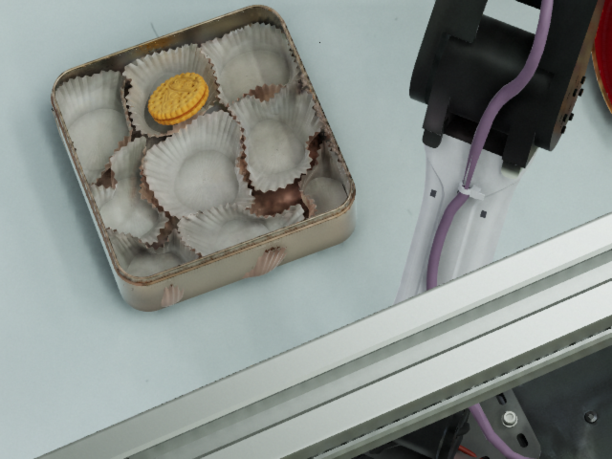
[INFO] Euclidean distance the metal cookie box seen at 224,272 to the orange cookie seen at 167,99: 0.15 m
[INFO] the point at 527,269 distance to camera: 0.68 m
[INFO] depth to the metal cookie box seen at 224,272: 1.70 m
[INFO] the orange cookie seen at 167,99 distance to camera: 1.76 m
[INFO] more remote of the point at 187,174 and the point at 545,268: the point at 187,174
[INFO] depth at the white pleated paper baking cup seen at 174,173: 1.76 m
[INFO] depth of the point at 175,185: 1.76 m
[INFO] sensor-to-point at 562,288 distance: 0.69 m
